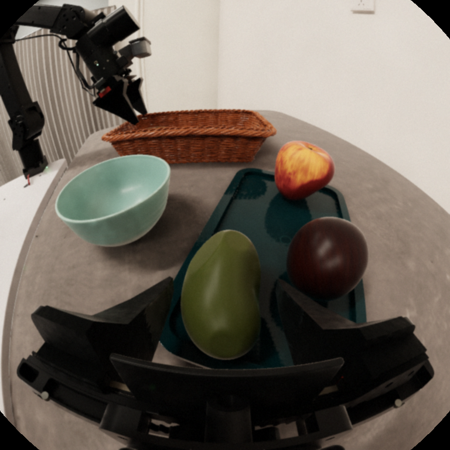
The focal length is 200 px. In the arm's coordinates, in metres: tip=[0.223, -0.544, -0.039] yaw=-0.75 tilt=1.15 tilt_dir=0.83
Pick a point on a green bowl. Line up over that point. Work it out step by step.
Green bowl: at (134, 197)
Where the gripper would land: (224, 306)
Gap right in the picture: about -0.114 m
Gap up in the picture: about 0.124 m
Picture right, in the arm's axes = (cos(yaw), sin(yaw)) = (cos(-0.75), sin(-0.75)) = (0.732, -0.682)
Picture up, in the arm's axes = (-sin(yaw), cos(yaw)) = (0.682, 0.732)
Move = gap right * picture right + gap up * picture up = -0.114 * (0.732, -0.682) + 0.124 * (0.682, 0.732) = (0.001, 0.169) m
New position = tip + move = (0.223, -0.544) + (0.001, 0.169) = (0.224, -0.375) m
Distance to move = sqrt(0.001^2 + 0.169^2) = 0.169 m
Lined up to begin with (within 0.02 m)? 0.169 >= 0.02, so no
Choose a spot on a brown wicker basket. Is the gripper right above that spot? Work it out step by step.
Brown wicker basket: at (186, 131)
Where the gripper would land: (224, 306)
Gap right in the picture: about -0.063 m
Gap up in the picture: about 0.222 m
Picture right, in the arm's axes = (cos(yaw), sin(yaw)) = (cos(-0.75), sin(-0.75)) = (0.732, -0.682)
Picture up, in the arm's axes = (-sin(yaw), cos(yaw)) = (0.682, 0.732)
Move = gap right * picture right + gap up * picture up = -0.063 * (0.732, -0.682) + 0.222 * (0.682, 0.732) = (0.105, 0.205) m
New position = tip + move = (0.223, -0.544) + (0.105, 0.205) = (0.328, -0.339) m
Distance to move = sqrt(0.105^2 + 0.205^2) = 0.230 m
Lined up (within 0.02 m)? 0.230 >= 0.02, so no
